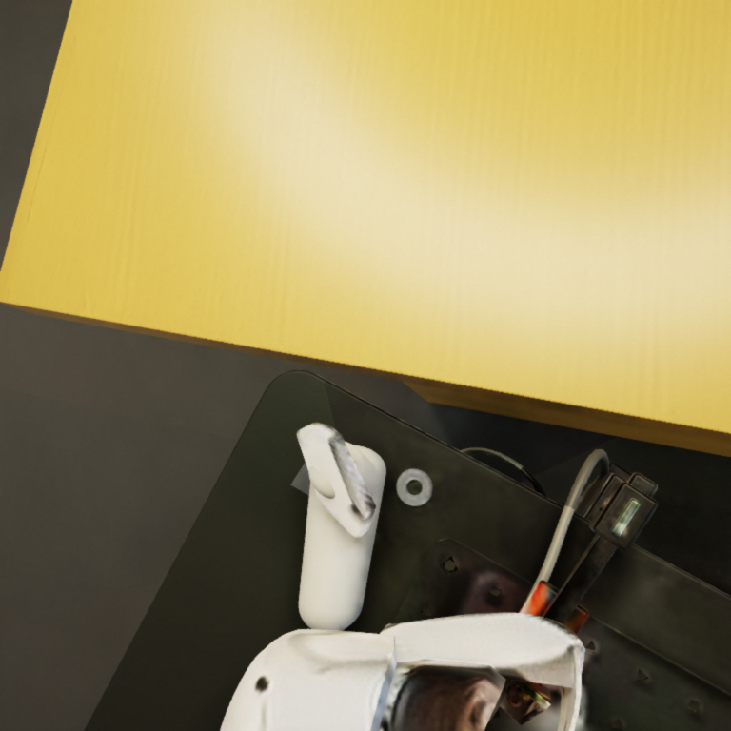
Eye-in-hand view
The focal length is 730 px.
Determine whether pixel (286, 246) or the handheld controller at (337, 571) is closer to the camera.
handheld controller at (337, 571)
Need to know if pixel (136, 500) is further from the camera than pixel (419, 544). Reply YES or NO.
YES
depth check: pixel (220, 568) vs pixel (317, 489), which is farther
pixel (220, 568)
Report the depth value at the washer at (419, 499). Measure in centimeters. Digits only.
38.6
